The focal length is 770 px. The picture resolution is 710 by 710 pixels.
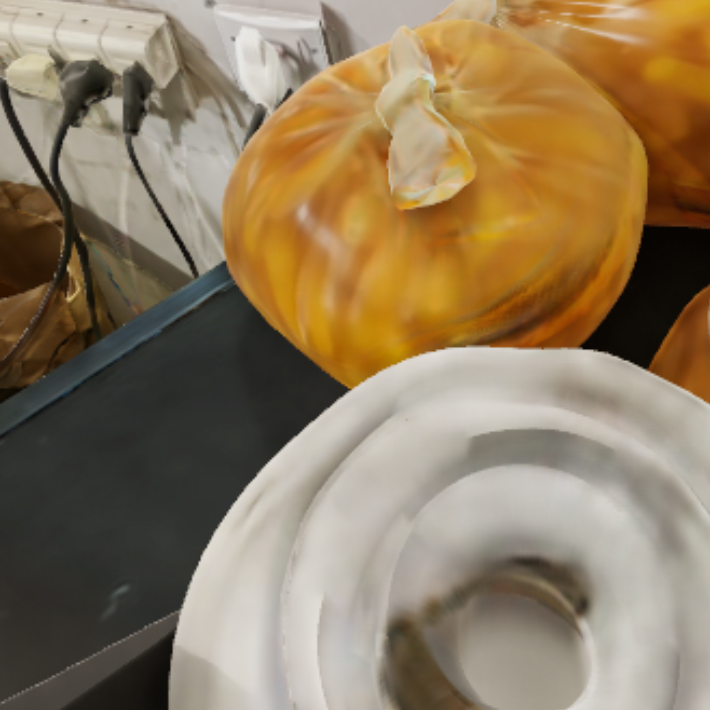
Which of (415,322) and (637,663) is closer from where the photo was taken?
(637,663)

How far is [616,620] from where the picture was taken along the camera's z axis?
0.095 m

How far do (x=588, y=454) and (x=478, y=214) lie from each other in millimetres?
133

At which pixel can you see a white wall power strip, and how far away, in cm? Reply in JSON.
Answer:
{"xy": [37, 29], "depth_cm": 70.7}

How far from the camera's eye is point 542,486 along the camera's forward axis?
104 millimetres

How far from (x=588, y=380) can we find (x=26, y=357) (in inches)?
33.53

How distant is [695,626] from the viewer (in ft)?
0.299

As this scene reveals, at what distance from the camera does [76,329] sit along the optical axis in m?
0.939

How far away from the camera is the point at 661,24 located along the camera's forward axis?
266 millimetres

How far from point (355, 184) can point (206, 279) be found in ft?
0.473

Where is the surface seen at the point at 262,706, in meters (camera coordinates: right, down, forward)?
(-0.010, 0.041, 0.096)

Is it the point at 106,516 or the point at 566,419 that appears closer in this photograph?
the point at 566,419

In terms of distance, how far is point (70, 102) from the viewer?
71.3cm

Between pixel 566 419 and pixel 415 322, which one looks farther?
pixel 415 322

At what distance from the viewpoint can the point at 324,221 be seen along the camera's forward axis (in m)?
0.238

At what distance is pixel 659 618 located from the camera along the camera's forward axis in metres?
0.093

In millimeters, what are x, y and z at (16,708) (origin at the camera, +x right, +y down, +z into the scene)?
(-32, 34, 85)

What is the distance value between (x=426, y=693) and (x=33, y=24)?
0.749 meters

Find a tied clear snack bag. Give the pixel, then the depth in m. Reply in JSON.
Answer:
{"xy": [702, 29], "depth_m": 0.262}
